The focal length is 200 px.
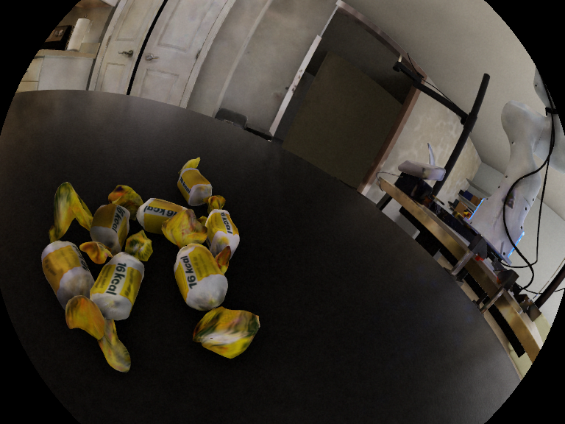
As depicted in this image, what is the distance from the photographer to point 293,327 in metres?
0.071

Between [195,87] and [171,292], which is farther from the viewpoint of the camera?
[195,87]

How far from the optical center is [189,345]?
4.8 centimetres

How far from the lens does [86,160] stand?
90 mm

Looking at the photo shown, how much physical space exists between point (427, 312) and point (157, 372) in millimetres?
170

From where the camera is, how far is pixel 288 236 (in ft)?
0.417

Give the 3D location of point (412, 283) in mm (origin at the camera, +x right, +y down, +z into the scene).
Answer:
(115, 63, 145)

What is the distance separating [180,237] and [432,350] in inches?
6.13

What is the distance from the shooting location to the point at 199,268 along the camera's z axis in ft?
0.198

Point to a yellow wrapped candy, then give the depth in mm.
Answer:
(121, 271), 45 mm

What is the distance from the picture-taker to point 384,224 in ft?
0.832

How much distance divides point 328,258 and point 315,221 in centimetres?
4.5

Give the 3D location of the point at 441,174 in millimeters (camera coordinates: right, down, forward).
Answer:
(455, -108, 444)

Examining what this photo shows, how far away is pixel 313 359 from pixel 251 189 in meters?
0.131

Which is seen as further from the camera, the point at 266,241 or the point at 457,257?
the point at 457,257

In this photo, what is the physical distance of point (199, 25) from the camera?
949 mm

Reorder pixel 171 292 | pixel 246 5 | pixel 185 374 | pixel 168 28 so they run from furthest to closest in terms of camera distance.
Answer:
1. pixel 246 5
2. pixel 168 28
3. pixel 171 292
4. pixel 185 374

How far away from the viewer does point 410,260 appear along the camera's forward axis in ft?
0.614
